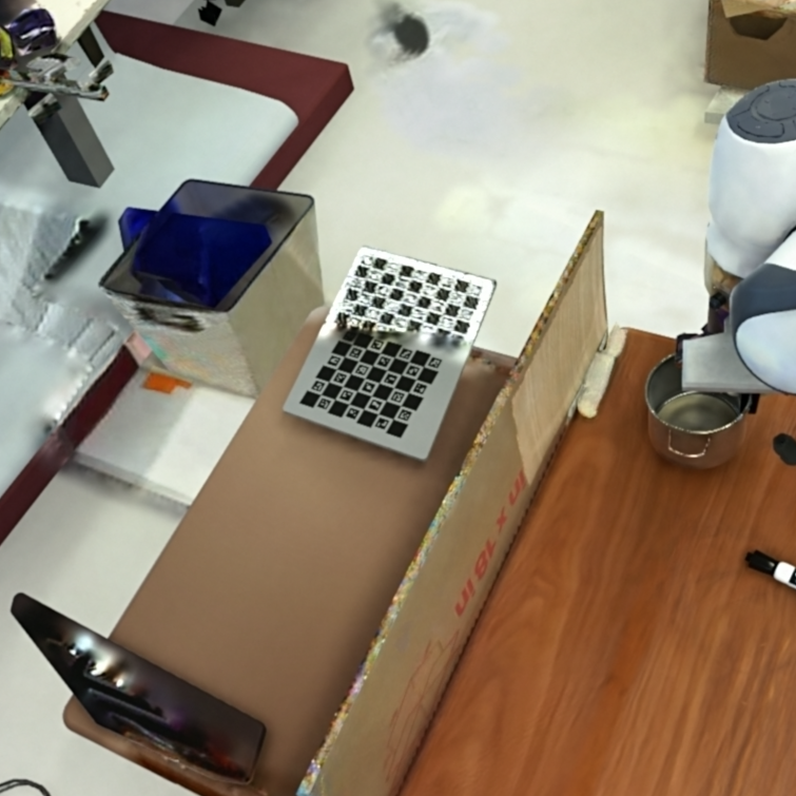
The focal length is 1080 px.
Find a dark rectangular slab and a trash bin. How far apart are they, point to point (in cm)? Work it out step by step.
Dark rectangular slab: pixel (204, 742), depth ≈ 111.0 cm
Trash bin: pixel (206, 317), depth ≈ 203.0 cm
Gap across the image ≈ 53.0 cm
Depth gap = 203.0 − 111.0 = 92.0 cm
Distance = √(gap across the image² + depth gap²) = √(53.0² + 92.0²) = 106.2 cm
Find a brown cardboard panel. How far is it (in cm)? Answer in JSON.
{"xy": [556, 368], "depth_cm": 105.1}
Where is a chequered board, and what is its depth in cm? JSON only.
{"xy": [355, 379], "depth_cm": 130.5}
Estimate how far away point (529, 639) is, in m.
0.99
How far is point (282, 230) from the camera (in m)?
2.23
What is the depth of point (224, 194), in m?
2.20
